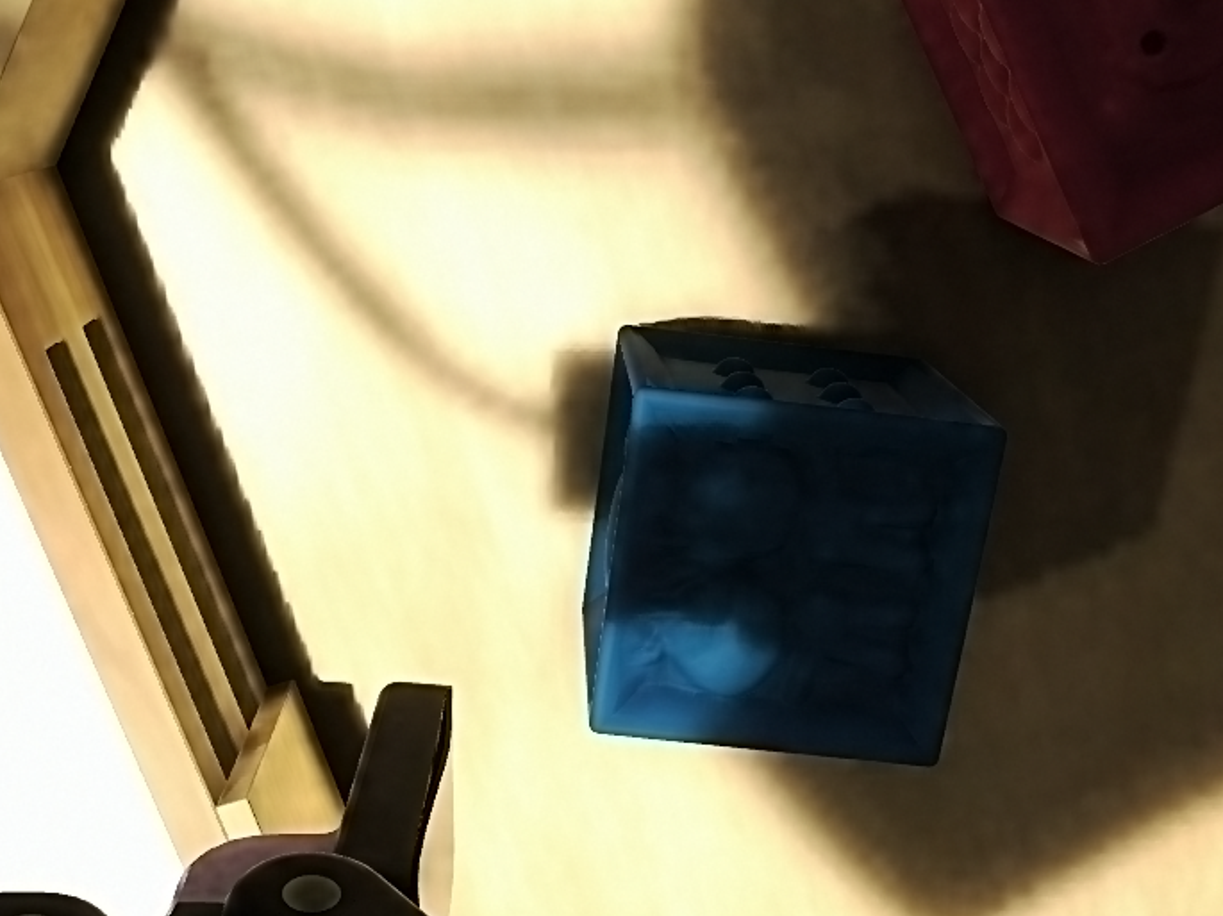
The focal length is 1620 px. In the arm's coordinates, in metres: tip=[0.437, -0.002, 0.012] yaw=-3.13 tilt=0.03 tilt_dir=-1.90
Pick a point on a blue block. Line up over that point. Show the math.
Blue block: at (768, 586)
Spot straight below the gripper: (779, 540)
Gap right in the picture ≈ 0.000 m
Gap up in the picture ≈ -0.008 m
Picture right, in the arm's axes = (cos(yaw), sin(yaw)) = (cos(-3.13), sin(-3.13)) = (-1.000, -0.012)
Picture up, in the arm's axes = (-sin(yaw), cos(yaw)) = (0.012, -1.000)
Move = gap right * picture right + gap up * picture up = 0.000 * (-1.000, -0.012) + (-0.008) * (0.012, -1.000) = (0.000, 0.008) m
Goal = tip + move = (0.437, -0.002) + (0.000, 0.008) = (0.437, 0.006) m
Distance to move = sqrt(0.000^2 + 0.008^2) = 0.008 m
Lined up already (within 0.02 m)? 0.008 < 0.02, so yes
